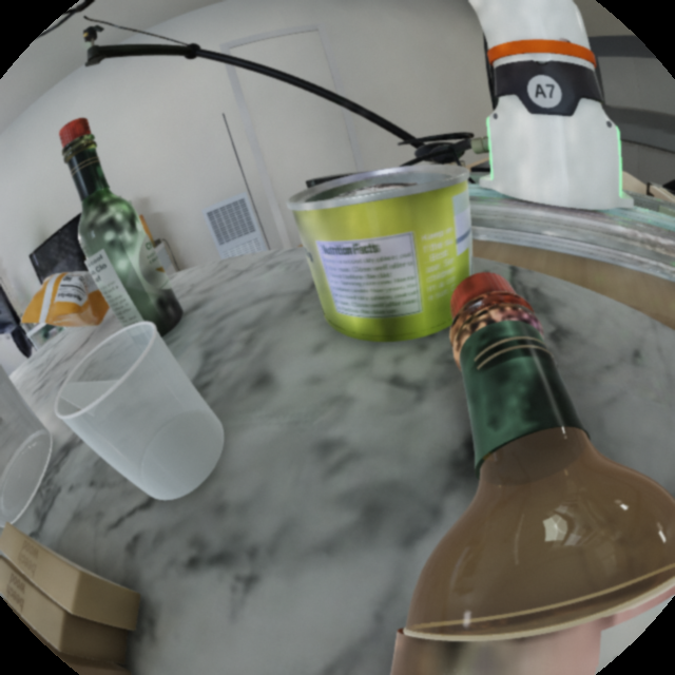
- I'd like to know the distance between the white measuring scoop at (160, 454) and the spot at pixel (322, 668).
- 74 millimeters
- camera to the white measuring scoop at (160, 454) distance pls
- 72 millimeters
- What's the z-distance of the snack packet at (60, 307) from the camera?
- 207 millimeters
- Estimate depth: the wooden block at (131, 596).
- 48 millimeters
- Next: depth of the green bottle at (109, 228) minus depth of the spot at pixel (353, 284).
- 26 millimeters
